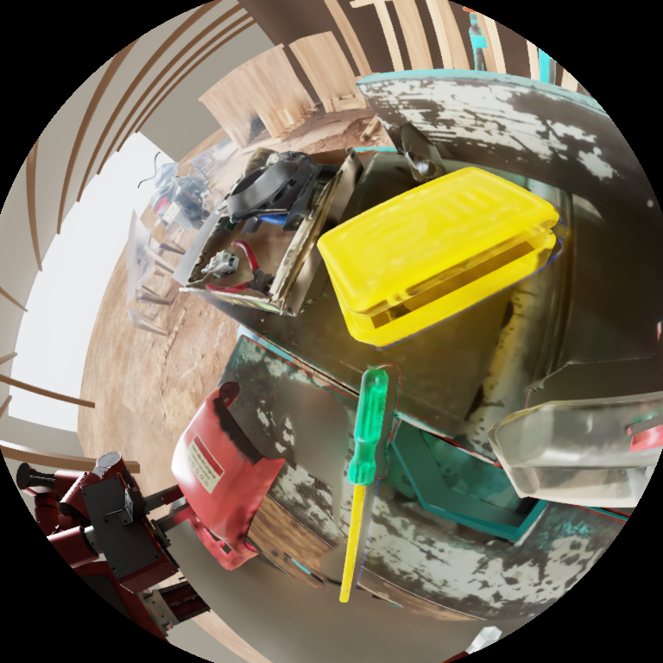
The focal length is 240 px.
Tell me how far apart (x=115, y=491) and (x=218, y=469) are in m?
0.225

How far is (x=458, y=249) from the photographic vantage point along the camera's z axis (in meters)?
0.149

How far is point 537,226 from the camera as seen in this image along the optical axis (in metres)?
0.123

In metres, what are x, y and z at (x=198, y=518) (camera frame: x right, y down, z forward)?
(-0.193, 0.271, 0.239)

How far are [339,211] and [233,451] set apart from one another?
295mm

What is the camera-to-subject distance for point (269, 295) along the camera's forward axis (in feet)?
0.985

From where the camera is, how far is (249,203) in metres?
0.309

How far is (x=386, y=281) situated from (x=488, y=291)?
0.319 feet

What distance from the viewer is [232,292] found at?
32.7cm

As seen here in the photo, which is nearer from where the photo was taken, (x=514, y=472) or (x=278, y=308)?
(x=514, y=472)

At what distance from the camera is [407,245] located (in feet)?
0.561

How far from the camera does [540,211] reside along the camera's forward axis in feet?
0.407

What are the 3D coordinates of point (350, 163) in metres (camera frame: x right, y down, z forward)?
(0.026, -0.234, 0.281)

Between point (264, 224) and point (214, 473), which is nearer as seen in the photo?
point (214, 473)

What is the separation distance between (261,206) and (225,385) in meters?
0.247

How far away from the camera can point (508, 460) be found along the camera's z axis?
79 mm

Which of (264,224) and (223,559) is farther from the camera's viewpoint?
(264,224)
